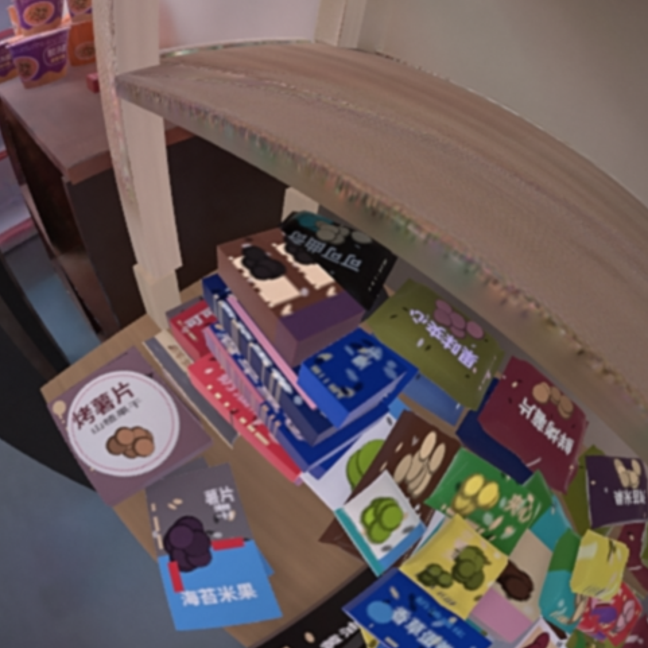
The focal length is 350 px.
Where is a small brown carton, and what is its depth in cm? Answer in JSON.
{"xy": [315, 321], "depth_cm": 20.7}
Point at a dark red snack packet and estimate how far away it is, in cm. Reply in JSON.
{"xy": [535, 404], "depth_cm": 34.0}
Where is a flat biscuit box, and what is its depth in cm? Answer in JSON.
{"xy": [128, 445], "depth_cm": 28.0}
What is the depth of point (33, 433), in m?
0.46
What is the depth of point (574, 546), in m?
0.18
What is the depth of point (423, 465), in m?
0.27
